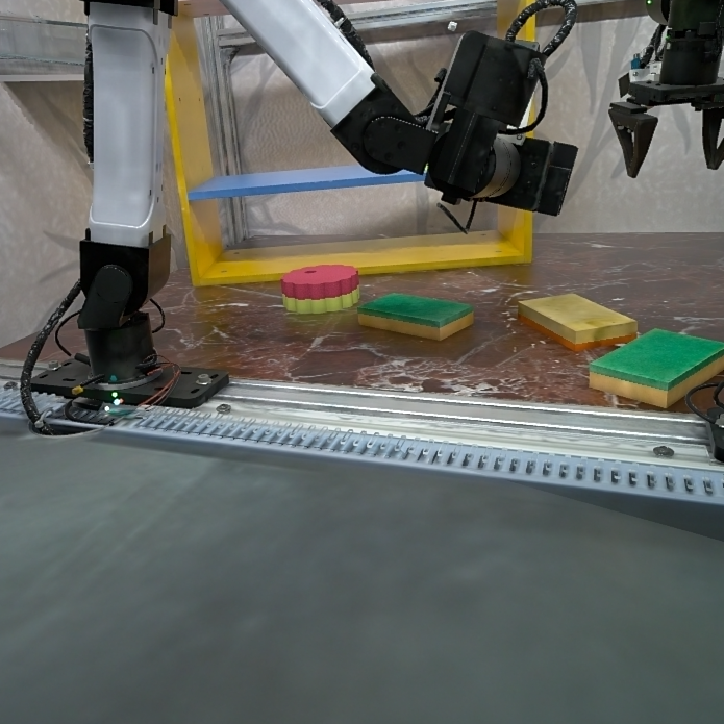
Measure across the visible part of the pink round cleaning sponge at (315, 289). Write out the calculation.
True size ≈ 10.2 cm
Opposite edges: (282, 294), (359, 283)
Size in pixels = √((359 - 282)² + (294 - 283)²) = 78 px
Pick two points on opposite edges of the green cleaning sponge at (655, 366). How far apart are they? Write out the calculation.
True size ≈ 8.9 cm
Opposite edges: (603, 356), (710, 378)
Size in pixels = √((710 - 603)² + (378 - 356)²) = 109 px
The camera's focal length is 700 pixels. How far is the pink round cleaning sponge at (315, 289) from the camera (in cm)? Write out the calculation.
Distance from the camera = focal length · true size / size in pixels = 700 · 10.2 / 78 = 91.5 cm
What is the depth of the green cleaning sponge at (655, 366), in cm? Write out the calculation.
Distance from the camera = focal length · true size / size in pixels = 700 · 8.9 / 109 = 57.2 cm
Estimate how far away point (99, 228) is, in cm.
61.3
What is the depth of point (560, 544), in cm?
40.7
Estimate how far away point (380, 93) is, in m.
0.555
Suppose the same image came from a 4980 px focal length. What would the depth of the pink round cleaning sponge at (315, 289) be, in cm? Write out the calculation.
Distance from the camera = focal length · true size / size in pixels = 4980 · 10.2 / 78 = 651.2 cm
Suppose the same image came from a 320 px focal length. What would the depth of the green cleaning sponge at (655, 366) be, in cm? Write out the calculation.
Distance from the camera = focal length · true size / size in pixels = 320 · 8.9 / 109 = 26.1 cm
